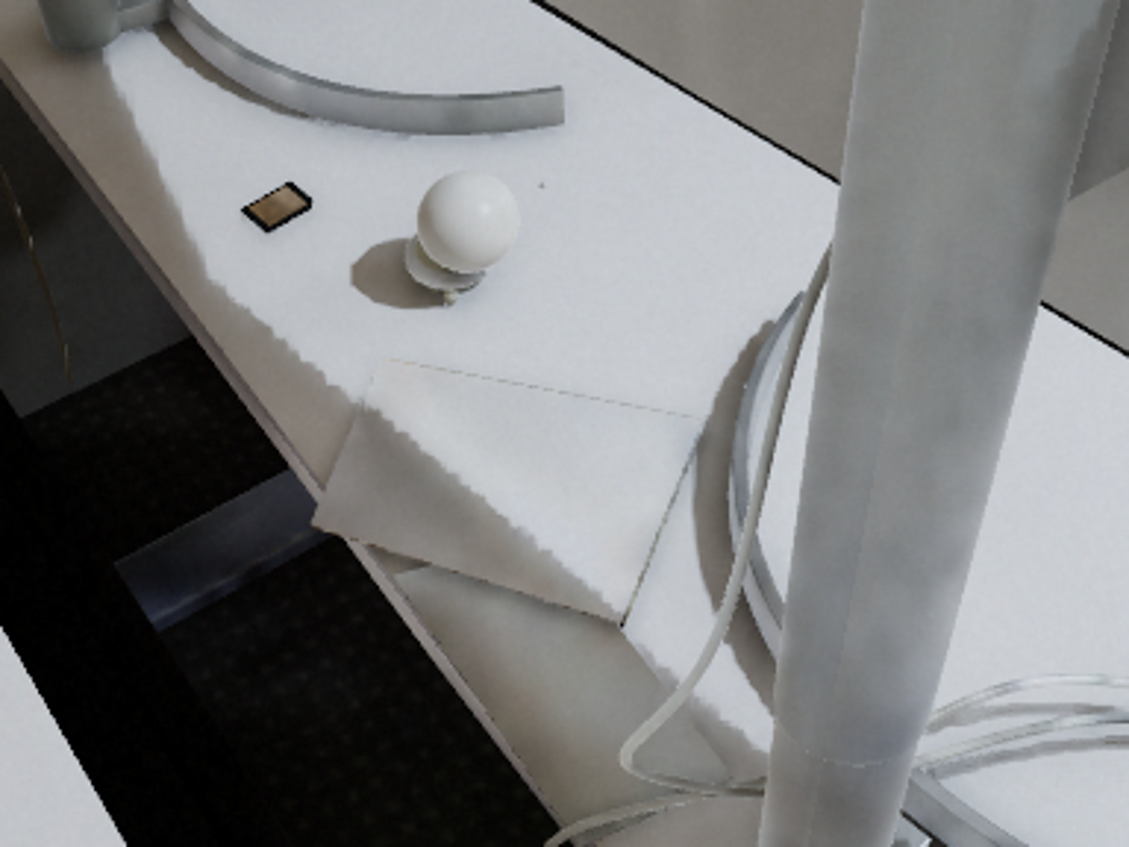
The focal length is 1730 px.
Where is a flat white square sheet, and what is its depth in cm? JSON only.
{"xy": [560, 472], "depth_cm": 76.0}
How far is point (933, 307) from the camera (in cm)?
36.1
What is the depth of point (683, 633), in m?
0.708
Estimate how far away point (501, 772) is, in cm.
157.8
